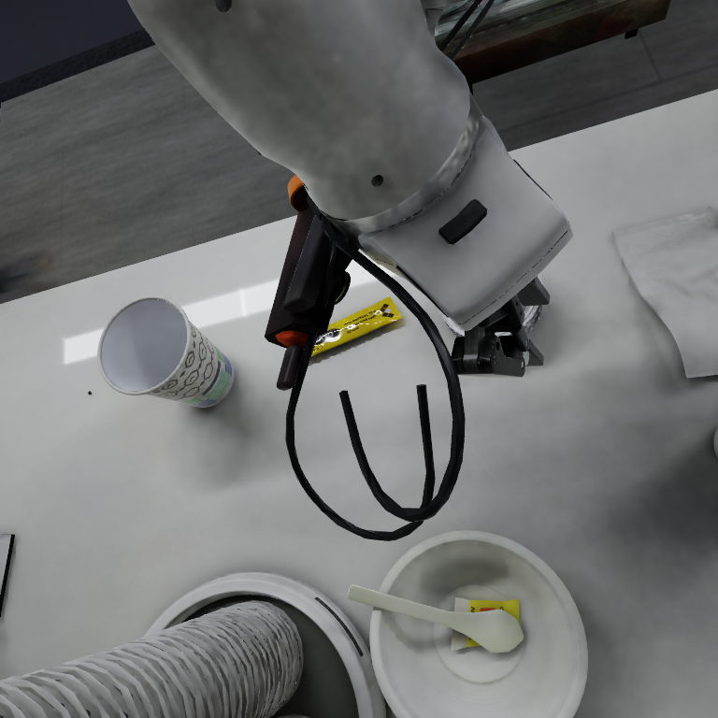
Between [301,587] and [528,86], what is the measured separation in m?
1.557

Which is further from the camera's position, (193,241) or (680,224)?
(193,241)

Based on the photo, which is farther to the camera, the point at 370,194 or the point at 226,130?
the point at 226,130

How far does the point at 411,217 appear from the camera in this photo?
0.840 feet

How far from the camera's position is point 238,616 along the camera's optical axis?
438 mm

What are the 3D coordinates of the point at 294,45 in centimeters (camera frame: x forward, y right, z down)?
(18.5, -2.1, -10.0)

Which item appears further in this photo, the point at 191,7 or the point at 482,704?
the point at 482,704

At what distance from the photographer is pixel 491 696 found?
1.468 ft

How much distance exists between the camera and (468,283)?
243 mm

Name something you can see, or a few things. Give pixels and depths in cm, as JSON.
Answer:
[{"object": "yellow packet", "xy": [379, 312], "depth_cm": 56.6}, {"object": "spoon", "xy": [496, 633], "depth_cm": 44.7}, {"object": "patterned paper cup", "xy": [193, 370], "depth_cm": 50.7}]

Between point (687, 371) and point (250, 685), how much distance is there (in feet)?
1.331

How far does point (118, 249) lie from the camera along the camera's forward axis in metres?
1.807

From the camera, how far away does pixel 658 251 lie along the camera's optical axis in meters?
0.519

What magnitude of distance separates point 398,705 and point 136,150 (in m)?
1.933

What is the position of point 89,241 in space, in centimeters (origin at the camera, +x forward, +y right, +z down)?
(184.8, -86.2, -37.5)

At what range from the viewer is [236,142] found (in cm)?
181.7

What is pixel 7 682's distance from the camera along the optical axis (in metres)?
0.255

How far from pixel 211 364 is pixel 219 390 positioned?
4.1 centimetres
